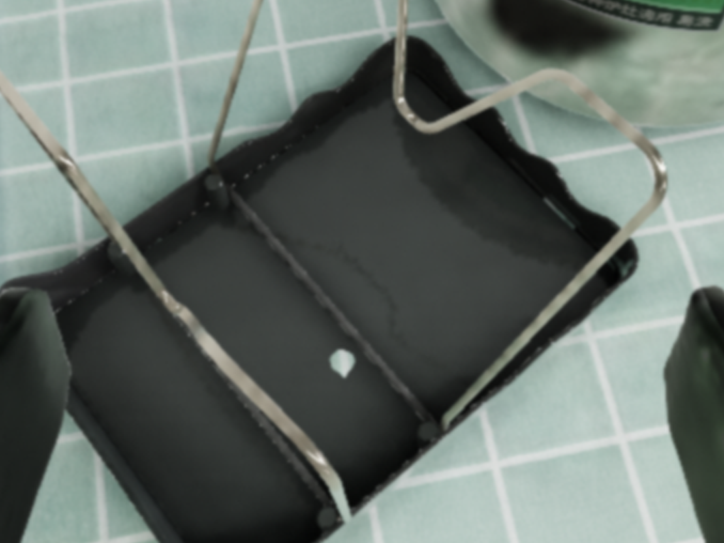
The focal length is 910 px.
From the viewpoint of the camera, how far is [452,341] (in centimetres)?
34.7

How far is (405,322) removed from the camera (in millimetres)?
350

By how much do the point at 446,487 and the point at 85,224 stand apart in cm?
17.8

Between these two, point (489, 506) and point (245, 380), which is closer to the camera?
point (245, 380)

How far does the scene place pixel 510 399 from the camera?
340 mm

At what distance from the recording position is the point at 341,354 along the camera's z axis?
34.5cm

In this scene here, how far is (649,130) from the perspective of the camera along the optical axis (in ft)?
1.255

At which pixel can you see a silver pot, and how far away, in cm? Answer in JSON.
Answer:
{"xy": [694, 23], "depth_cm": 30.9}

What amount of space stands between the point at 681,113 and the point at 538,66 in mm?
61

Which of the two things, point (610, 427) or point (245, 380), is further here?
point (610, 427)

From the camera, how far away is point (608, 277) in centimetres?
35.5

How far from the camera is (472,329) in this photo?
348 millimetres

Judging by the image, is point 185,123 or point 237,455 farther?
point 185,123

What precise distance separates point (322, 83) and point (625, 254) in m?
0.149

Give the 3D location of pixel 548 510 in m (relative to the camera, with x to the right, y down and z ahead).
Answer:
(0.067, 0.085, 0.325)

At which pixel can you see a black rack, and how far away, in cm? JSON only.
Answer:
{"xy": [271, 265], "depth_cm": 36.0}

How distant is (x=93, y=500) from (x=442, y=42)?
23.8cm

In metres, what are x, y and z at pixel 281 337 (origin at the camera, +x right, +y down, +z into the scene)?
(-0.031, 0.025, 0.349)

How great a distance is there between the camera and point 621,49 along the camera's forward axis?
1.084ft
